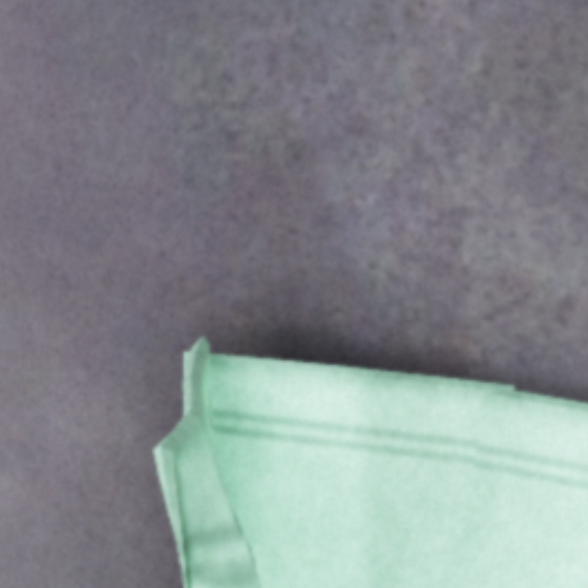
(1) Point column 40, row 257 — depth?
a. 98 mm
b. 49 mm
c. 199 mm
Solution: c
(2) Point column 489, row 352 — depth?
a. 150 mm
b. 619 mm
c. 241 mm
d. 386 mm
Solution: a
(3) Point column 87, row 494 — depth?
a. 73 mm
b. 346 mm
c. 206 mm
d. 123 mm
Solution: c
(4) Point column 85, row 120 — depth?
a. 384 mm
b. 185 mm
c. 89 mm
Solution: b
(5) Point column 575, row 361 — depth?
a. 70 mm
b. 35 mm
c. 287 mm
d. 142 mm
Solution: d
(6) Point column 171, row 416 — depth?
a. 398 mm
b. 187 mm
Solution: b
